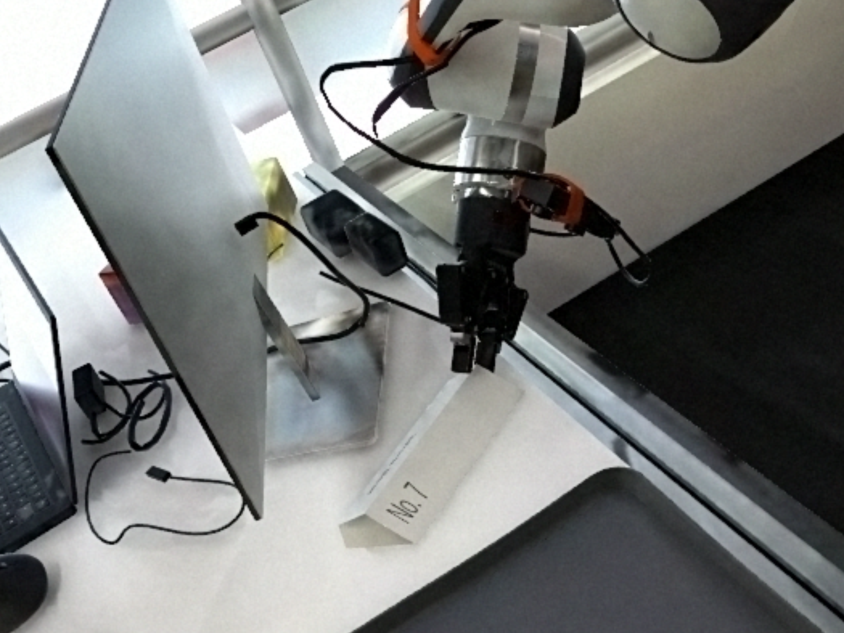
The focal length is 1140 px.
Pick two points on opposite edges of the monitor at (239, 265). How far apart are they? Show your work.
Actual span ~ 46.4 cm
Opposite edges: (98, 17), (343, 449)
Span in the image = sqrt((343 - 98)**2 + (449 - 17)**2) = 497 px
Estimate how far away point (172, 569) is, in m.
1.109
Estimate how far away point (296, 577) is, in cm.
104.4
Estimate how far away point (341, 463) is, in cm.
115.0
